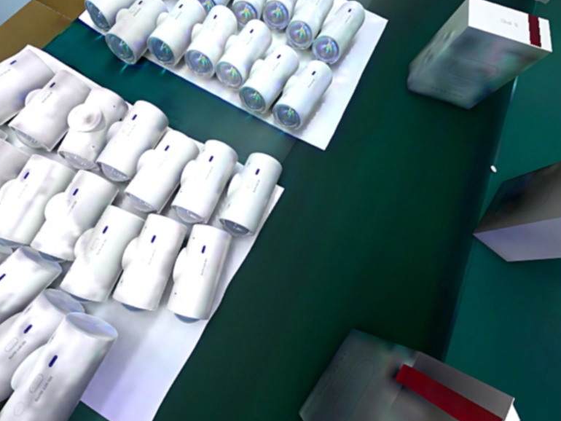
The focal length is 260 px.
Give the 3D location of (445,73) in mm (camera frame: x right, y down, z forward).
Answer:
(240, -210, 430)

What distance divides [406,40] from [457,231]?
35.6cm

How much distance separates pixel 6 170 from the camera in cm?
24.4

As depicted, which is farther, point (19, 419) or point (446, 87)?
point (446, 87)

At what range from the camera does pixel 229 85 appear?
0.384 meters

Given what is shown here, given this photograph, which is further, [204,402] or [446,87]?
[446,87]

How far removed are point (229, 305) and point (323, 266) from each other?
0.130 metres

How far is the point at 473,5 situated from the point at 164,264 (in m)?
0.513

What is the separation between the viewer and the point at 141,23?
332 mm

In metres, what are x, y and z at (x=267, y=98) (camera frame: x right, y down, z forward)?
(-0.026, -0.155, 0.350)

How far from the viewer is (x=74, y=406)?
190 millimetres

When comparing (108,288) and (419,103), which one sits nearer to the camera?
(108,288)

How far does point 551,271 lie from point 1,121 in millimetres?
776

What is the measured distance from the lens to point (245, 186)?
301 mm

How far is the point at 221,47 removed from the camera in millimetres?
360

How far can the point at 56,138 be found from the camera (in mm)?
283

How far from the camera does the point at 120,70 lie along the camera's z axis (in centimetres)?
35.2
